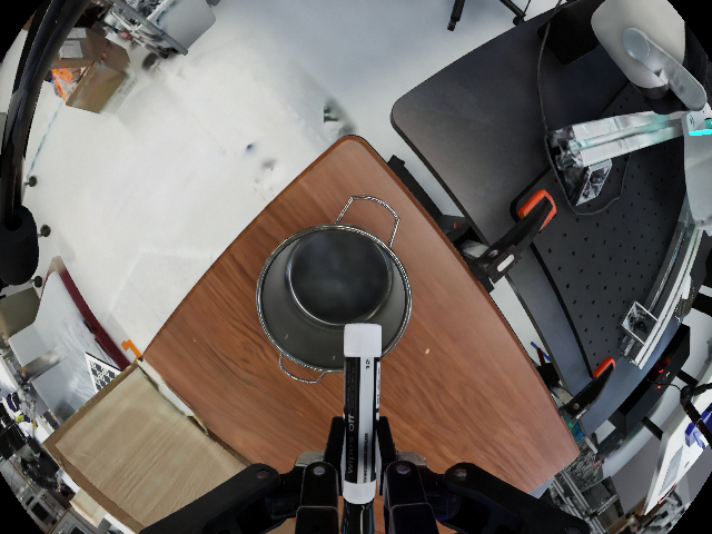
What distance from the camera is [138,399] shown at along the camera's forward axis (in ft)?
0.752

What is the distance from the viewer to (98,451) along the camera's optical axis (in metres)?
0.147

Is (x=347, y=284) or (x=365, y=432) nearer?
(x=365, y=432)

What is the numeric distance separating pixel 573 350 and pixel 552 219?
182mm

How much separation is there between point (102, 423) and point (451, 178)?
0.422 meters

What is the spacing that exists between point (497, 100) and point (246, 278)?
11.53 inches

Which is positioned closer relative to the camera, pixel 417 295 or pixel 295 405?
pixel 417 295

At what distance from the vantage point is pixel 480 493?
0.215 ft

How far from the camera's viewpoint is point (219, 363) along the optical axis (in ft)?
0.835

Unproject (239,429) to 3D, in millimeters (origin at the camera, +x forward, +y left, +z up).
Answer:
(275, 136, -191)

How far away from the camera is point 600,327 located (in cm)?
25.8

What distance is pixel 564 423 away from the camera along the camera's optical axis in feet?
0.924

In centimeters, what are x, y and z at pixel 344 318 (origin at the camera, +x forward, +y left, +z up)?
(23.9, 1.0, -4.4)

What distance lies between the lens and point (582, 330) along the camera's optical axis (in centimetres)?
25.8

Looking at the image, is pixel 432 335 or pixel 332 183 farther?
pixel 432 335

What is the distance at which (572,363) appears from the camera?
0.281 meters

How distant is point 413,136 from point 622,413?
4.019 ft

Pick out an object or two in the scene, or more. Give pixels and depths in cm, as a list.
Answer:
- silver metal container (333,288): 23.3 cm
- black clamp (504,260): 20.6 cm
